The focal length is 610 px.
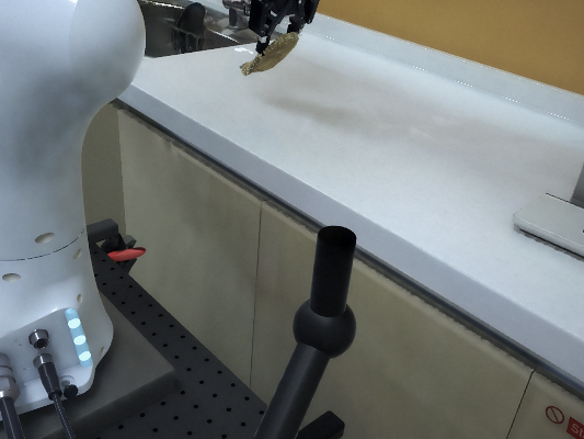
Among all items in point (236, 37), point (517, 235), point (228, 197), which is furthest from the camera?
point (236, 37)

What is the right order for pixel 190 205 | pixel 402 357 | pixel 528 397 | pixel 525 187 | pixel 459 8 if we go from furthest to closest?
pixel 459 8 → pixel 190 205 → pixel 525 187 → pixel 402 357 → pixel 528 397

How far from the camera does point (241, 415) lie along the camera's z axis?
0.65 meters

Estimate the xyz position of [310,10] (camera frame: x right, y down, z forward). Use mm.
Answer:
(32, -356, 1038)

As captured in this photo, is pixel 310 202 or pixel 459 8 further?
pixel 459 8

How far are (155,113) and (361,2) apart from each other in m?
0.64

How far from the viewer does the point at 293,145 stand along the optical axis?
96.5 centimetres

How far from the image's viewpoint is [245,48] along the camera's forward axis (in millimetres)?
1418

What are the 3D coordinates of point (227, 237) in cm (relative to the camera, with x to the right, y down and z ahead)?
(-11.5, 3.2, 108.1)

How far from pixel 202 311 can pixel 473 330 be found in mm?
644

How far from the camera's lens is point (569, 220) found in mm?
776

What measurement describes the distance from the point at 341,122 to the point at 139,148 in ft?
1.40

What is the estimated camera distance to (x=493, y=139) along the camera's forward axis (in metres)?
1.05

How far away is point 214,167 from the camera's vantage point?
106.3 centimetres

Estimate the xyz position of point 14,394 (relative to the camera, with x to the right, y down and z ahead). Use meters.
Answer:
(-0.235, 0.148, 0.515)

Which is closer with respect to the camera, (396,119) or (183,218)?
(396,119)

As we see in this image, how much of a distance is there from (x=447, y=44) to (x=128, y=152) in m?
0.73

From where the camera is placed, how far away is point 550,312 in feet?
2.12

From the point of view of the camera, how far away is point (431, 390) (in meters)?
0.81

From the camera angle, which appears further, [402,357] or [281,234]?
[281,234]

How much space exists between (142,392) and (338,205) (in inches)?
13.76

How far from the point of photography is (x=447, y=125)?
1.09 m

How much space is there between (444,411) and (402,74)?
78.9cm
